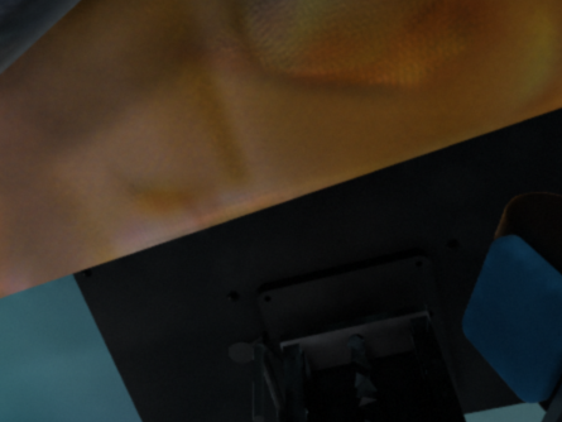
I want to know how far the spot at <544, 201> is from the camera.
About 121 mm from the camera.

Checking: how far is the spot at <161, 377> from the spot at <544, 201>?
About 701 mm.

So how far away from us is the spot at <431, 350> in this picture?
It's roughly 635 mm from the lens.

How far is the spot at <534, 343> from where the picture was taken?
It's about 111 mm away.

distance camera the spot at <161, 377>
The camera is 775 mm from the spot at <161, 377>.

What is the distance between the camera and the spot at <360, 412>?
It's roughly 643 mm from the lens.

